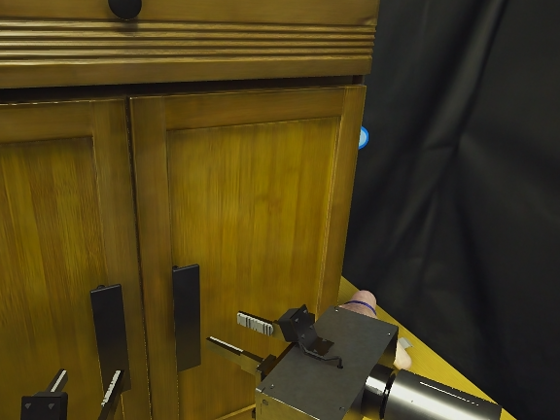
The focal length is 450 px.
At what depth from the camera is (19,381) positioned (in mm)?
465

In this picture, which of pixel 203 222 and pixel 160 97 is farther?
pixel 203 222

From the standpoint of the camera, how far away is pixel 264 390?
1.215ft

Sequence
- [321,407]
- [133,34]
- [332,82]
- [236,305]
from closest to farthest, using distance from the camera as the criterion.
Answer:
[321,407] → [133,34] → [332,82] → [236,305]

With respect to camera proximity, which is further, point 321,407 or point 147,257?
point 147,257

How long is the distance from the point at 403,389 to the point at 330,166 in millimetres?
282

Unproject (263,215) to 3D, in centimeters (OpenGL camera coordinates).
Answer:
(-1.9, -0.6, -54.4)

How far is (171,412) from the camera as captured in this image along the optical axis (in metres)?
0.586

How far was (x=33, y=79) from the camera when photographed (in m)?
0.359

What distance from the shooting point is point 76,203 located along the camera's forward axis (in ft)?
1.397

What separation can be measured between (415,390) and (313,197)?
0.881 ft

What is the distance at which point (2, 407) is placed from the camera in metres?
0.466

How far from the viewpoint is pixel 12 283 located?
1.387ft

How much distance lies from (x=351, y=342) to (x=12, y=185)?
33.8cm

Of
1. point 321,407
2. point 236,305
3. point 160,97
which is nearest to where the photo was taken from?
point 321,407

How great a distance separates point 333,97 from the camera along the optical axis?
52.4 cm

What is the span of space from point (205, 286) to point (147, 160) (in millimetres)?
177

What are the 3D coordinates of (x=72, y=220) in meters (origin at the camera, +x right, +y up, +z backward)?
(-0.201, -0.010, -0.430)

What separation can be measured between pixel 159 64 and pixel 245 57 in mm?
87

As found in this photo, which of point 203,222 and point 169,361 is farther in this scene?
point 169,361

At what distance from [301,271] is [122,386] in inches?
11.07

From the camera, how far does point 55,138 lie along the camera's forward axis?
39.1 cm

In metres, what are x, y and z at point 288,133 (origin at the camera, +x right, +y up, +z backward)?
(0.009, 0.087, -0.517)
